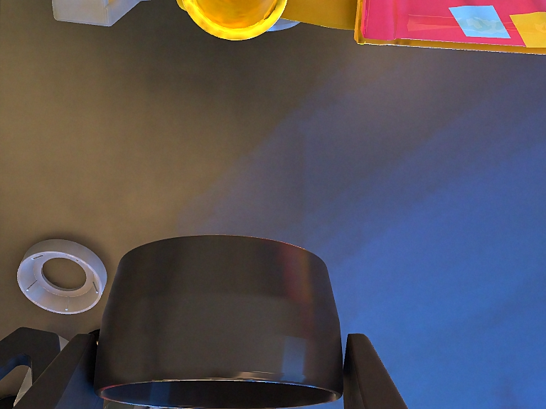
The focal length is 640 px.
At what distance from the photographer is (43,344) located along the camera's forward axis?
22.6 centimetres

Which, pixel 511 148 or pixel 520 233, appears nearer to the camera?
pixel 511 148

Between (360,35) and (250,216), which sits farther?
(250,216)

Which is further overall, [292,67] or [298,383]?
[292,67]

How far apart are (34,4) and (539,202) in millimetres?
214

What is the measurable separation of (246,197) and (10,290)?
128mm

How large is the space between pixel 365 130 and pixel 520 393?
0.604 feet

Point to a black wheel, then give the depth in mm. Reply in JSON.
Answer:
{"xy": [194, 341], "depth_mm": 93}

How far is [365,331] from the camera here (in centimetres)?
31.6

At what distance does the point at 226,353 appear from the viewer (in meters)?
0.09

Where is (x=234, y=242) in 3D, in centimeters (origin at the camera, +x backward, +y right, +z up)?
(-10.2, -0.6, -0.6)

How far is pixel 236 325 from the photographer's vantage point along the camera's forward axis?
0.10 metres

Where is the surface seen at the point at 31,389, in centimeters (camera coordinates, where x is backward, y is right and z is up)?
(-9.6, -3.6, -2.8)

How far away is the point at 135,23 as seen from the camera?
22.9cm

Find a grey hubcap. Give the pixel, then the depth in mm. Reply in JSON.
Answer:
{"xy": [29, 277], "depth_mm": 295}

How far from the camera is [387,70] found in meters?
0.24

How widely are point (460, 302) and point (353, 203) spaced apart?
0.08 m

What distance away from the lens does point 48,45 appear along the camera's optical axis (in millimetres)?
235

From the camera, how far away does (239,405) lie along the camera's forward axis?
129mm
